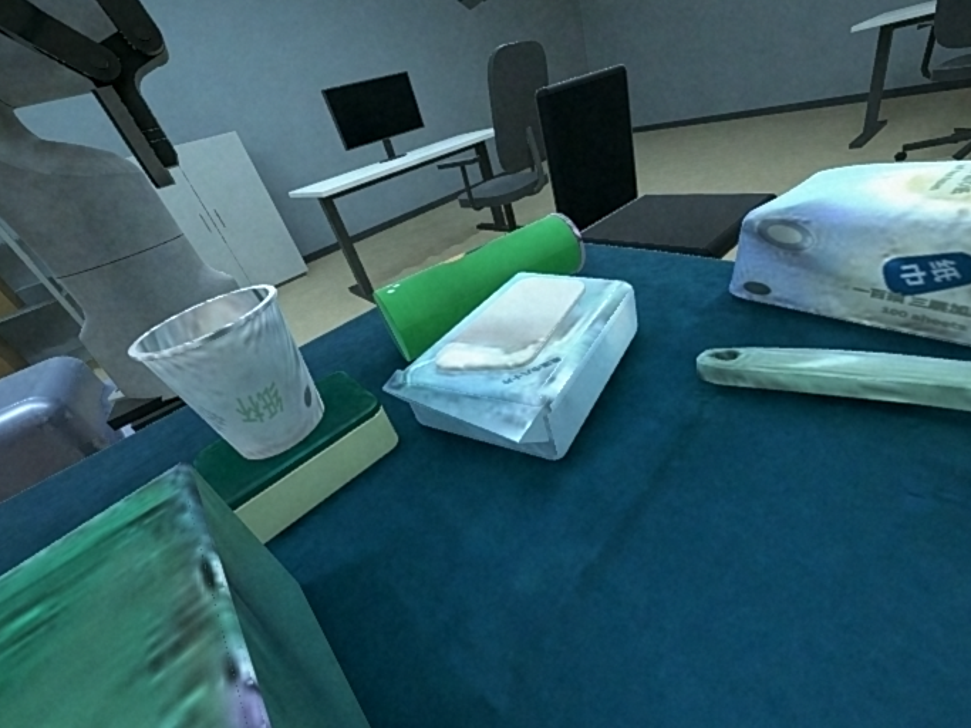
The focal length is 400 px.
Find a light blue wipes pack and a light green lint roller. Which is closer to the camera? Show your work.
Light blue wipes pack: pixel (553, 351), depth ≈ 23.9 cm
Light green lint roller: pixel (825, 371), depth ≈ 20.8 cm
Comparison: 20.8 < 23.9
Answer: light green lint roller
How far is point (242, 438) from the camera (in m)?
0.23
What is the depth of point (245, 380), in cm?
21.2
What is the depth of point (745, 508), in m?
0.18
